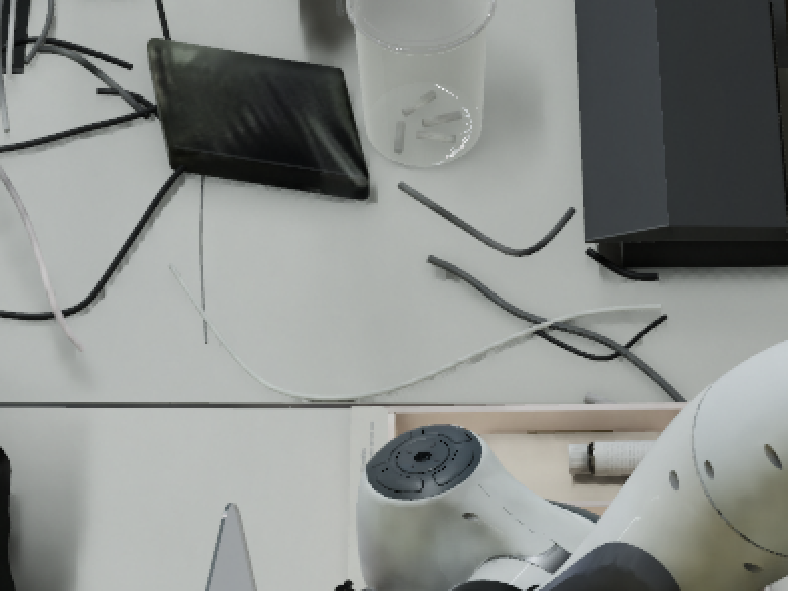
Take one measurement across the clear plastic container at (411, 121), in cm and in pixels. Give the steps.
Actual span ≈ 9.1 cm
Edges: (361, 99), (483, 95)
Span in pixels = √((483 − 361)² + (99 − 95)²) = 122 px
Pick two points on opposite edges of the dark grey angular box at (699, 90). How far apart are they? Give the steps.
Actual span ≈ 14.6 cm
Edges: (579, 96), (775, 87)
Span in pixels = √((775 − 579)² + (96 − 87)²) = 196 px
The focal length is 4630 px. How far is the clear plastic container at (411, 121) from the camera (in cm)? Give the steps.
Distance = focal length × actual span / span in pixels = 4630 × 9.1 / 122 = 345.4 cm
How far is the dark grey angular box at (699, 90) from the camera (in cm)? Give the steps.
Distance = focal length × actual span / span in pixels = 4630 × 14.6 / 196 = 344.9 cm
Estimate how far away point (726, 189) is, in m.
3.38
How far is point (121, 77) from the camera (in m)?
3.57
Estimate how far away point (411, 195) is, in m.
3.46
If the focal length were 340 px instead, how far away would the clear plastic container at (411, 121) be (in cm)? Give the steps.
Distance = focal length × actual span / span in pixels = 340 × 9.1 / 122 = 25.4 cm
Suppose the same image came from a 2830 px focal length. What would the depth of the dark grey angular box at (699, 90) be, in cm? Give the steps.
Distance = focal length × actual span / span in pixels = 2830 × 14.6 / 196 = 210.8 cm
